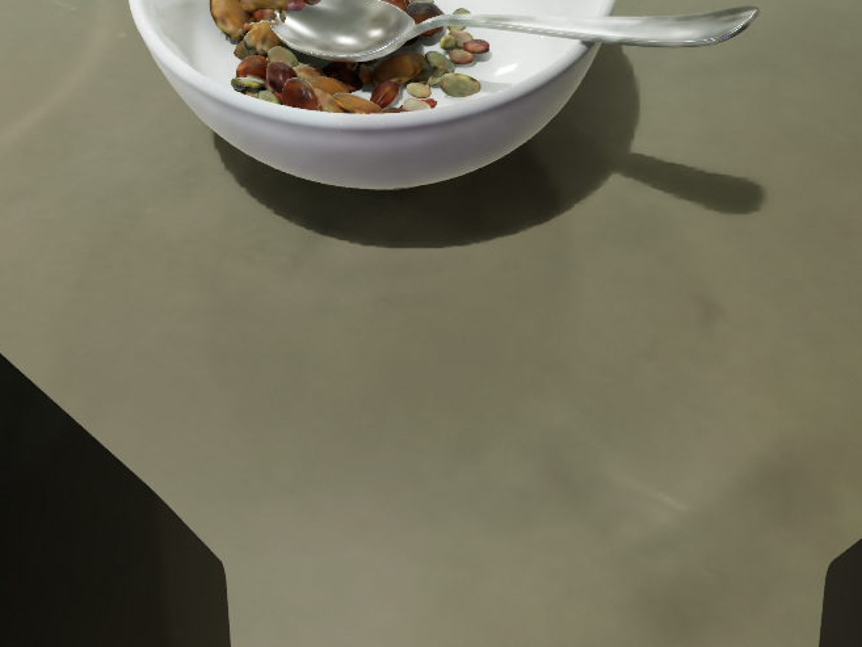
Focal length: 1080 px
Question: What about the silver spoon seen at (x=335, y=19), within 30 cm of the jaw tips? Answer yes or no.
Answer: no

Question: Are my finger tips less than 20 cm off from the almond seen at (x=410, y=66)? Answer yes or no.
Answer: no

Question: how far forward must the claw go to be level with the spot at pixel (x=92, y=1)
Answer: I'd say 40.9 cm.

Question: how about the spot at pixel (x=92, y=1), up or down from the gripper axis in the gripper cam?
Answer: In the picture, up.

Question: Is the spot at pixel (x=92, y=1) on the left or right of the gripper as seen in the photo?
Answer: For the spot at pixel (x=92, y=1), it's left.

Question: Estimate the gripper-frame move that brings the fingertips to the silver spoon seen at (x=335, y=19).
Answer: Go 5.8 cm to the left, 3.6 cm up and 35.1 cm forward.

